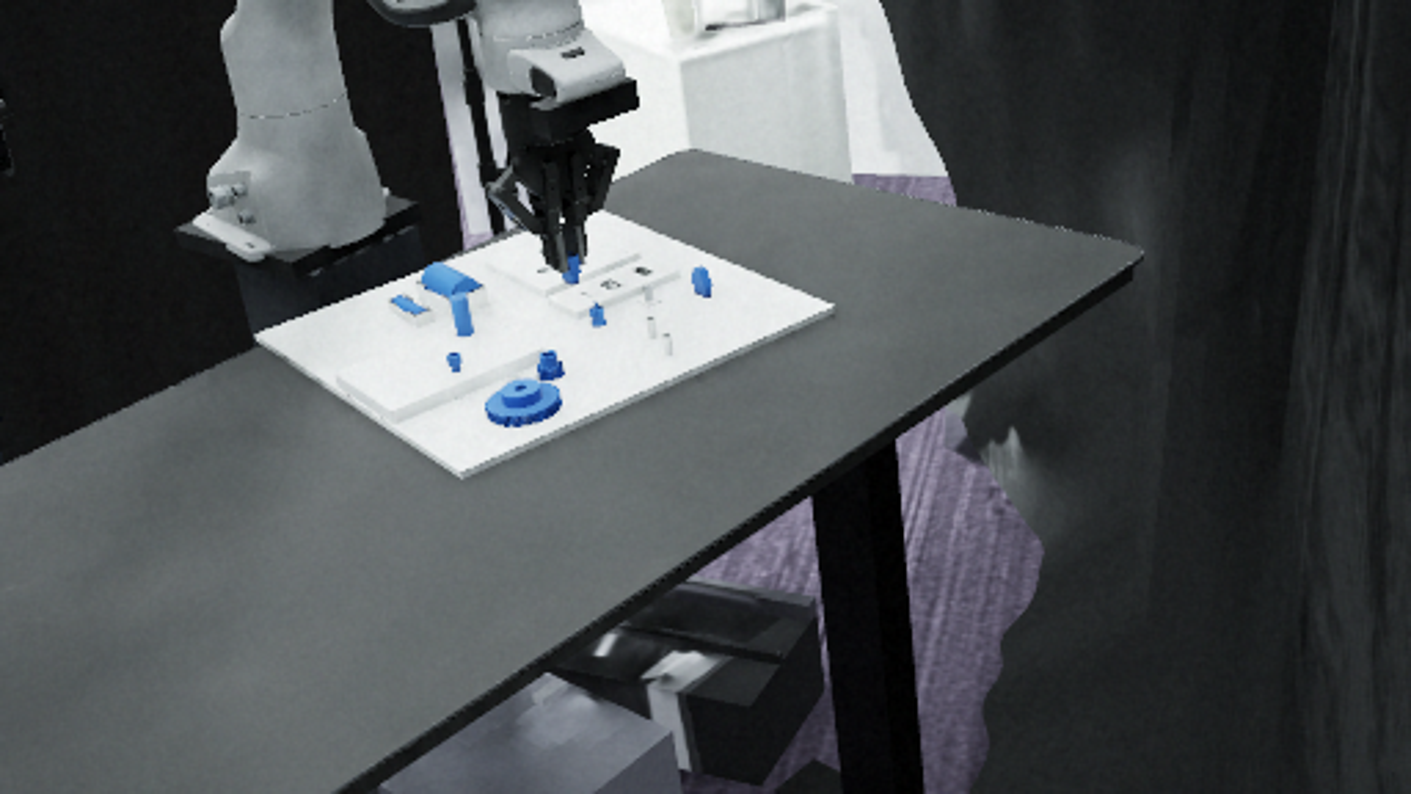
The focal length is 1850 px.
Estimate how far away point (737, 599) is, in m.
2.34
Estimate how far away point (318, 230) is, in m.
1.87
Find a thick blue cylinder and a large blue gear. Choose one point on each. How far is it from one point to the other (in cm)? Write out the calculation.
Thick blue cylinder: at (453, 282), depth ≈ 169.5 cm
Large blue gear: at (519, 412), depth ≈ 149.5 cm
Offset in the image plane ≈ 14.2 cm
Depth offset = 169.5 − 149.5 = 20.0 cm
Straight-line distance = √(offset in the image plane² + depth offset²) = √(14.2² + 20.0²) = 24.5 cm
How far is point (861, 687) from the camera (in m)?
1.99
